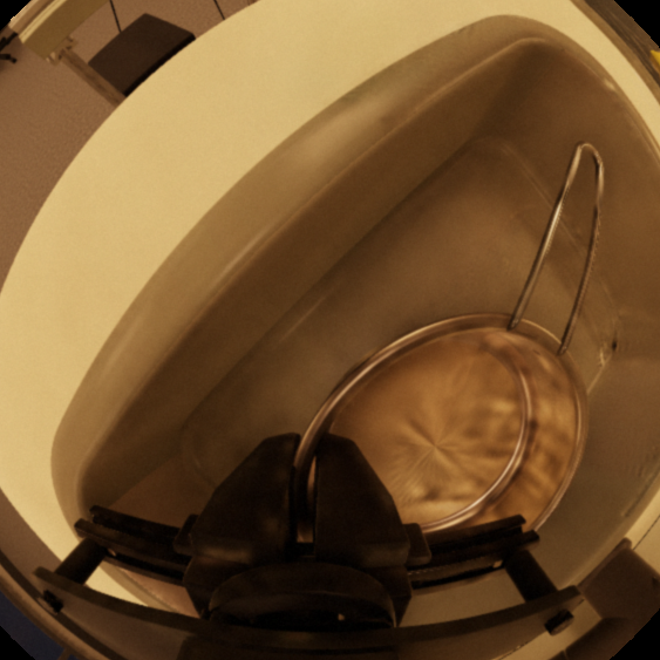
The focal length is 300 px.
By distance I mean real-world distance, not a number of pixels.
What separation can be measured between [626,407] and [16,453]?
255 millimetres

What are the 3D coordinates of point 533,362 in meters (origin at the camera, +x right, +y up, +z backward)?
(0.069, -0.011, -0.086)

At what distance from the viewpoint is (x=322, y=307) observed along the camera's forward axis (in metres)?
0.12

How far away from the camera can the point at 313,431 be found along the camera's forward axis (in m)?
0.07

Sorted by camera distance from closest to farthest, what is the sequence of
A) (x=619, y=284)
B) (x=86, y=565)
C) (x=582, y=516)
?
(x=86, y=565) → (x=582, y=516) → (x=619, y=284)

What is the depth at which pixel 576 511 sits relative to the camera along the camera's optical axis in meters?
0.08

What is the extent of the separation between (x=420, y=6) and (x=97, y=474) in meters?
0.16

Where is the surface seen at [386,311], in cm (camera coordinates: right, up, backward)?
(2.2, 0.7, -11.6)

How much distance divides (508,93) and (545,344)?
8.9 centimetres

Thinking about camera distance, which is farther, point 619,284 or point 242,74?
point 619,284

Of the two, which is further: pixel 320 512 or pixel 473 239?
pixel 473 239

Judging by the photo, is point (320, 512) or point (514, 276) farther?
point (514, 276)

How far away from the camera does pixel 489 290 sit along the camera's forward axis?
0.12 m

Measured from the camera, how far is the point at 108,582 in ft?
0.20

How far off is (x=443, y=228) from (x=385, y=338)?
0.05 metres

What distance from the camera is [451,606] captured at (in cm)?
9.0

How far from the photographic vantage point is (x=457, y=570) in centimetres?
4.1

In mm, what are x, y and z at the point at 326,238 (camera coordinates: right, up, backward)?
(-1, 22, -72)

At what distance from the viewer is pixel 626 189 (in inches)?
2.67

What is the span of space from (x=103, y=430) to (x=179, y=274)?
0.131 feet

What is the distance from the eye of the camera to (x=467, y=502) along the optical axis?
104mm

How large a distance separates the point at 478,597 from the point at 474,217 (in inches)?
6.66

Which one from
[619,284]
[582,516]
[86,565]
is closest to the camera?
[86,565]
